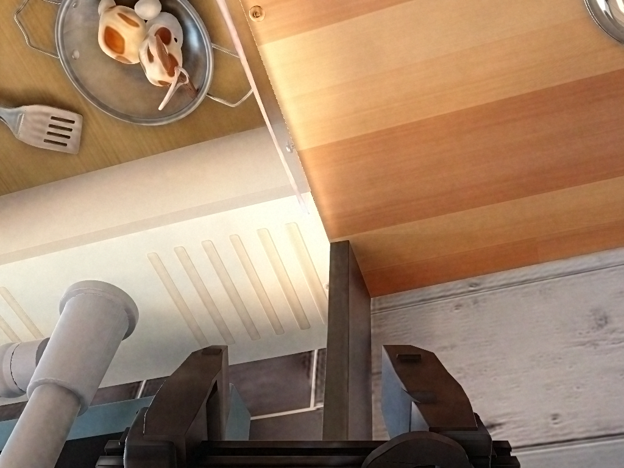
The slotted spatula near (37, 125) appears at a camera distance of 436 mm.
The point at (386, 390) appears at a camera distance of 186 mm.
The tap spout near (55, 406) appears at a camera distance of 335 mm.
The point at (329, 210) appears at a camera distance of 353 mm.
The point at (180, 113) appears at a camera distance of 405 mm.
